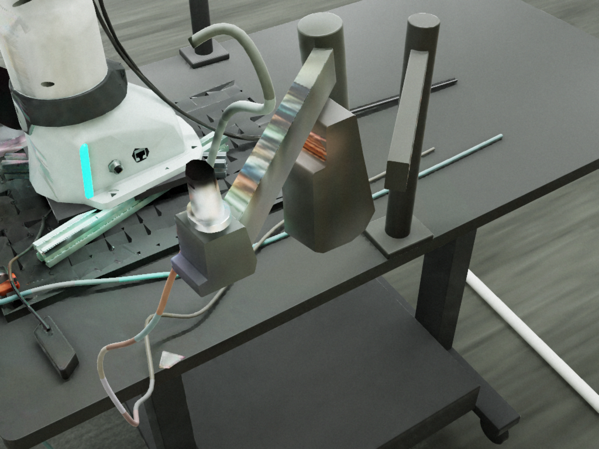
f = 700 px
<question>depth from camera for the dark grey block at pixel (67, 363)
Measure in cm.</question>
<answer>72 cm or so.</answer>
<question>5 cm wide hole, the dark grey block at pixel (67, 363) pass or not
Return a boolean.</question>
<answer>true</answer>
